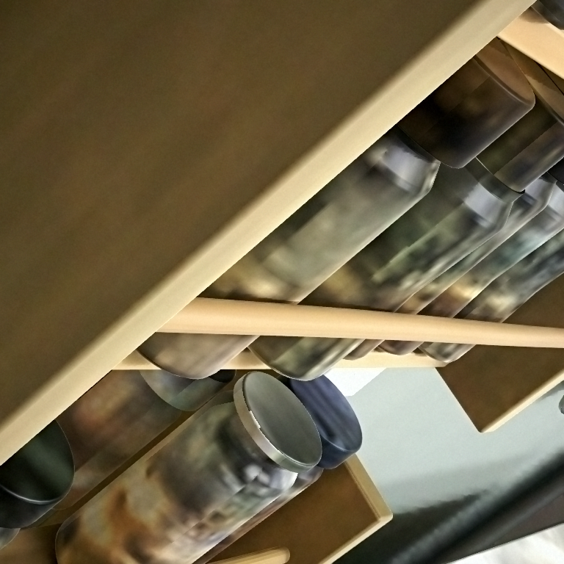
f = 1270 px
**What depth does the camera see point x=279, y=18 at?**
Approximately 8.5in

**point x=338, y=183 further than 8in from cam
(yes/no)**
Yes

**need distance point x=279, y=18 to point x=15, y=277**
Approximately 2.8in

